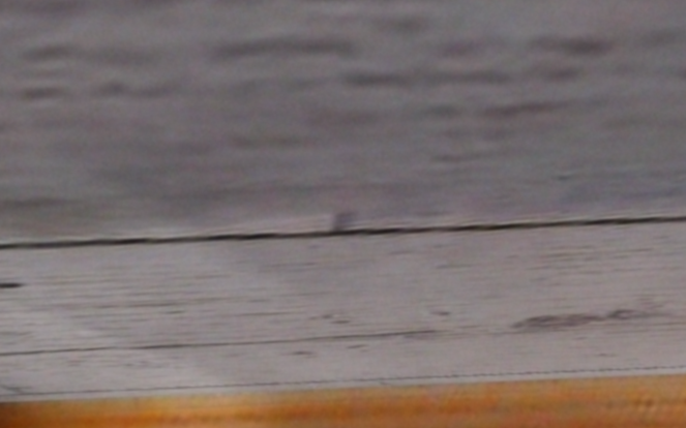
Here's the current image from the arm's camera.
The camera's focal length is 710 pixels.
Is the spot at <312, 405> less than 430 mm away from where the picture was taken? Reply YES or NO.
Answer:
YES.
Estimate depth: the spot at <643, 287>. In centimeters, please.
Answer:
9.7 cm.
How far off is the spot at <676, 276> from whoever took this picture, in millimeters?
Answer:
92 mm.
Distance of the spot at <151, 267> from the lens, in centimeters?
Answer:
7.5 cm.
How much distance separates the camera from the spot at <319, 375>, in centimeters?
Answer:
15.9 cm.
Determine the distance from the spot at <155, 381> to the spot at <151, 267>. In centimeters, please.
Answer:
8.8 cm.
